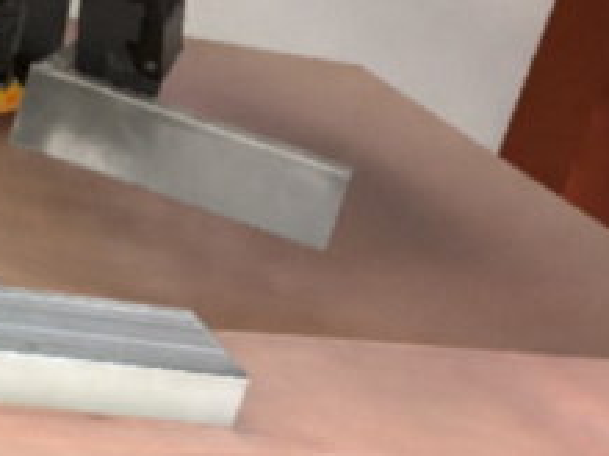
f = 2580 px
Q1. Estimate the distance that separates the spot at pixel (184, 404) and the long silver metal channel at (59, 371). Give it in centimetres.
A1. 5.0 centimetres

Q2. Any idea how far the spot at pixel (549, 117) is from the spot at pixel (602, 316)? Give it in centimetres.
A2. 36.7 centimetres

Q3. Between the long silver metal channel at (59, 371) and the spot at pixel (602, 316), what's closest to the camera?
A3. the long silver metal channel at (59, 371)

Q4. From the camera's point of view, is the spot at pixel (549, 117) or the spot at pixel (62, 17) farther away?
A4. the spot at pixel (549, 117)

Q5. Compare the depth of the spot at pixel (81, 435) and the spot at pixel (427, 402); which is closer to the camera?
A5. the spot at pixel (81, 435)

Q6. How far is the spot at pixel (184, 404) from me, looking through this camera? Give it in centimetres.
A6. 84.7 centimetres

Q7. I need to know: is the spot at pixel (319, 418) over 42 centimetres from the camera? True or false?
A7. true

Q8. Can you estimate how far the spot at pixel (62, 17) is from the spot at pixel (319, 418)? Give it in centimetres.
A8. 26.1 centimetres

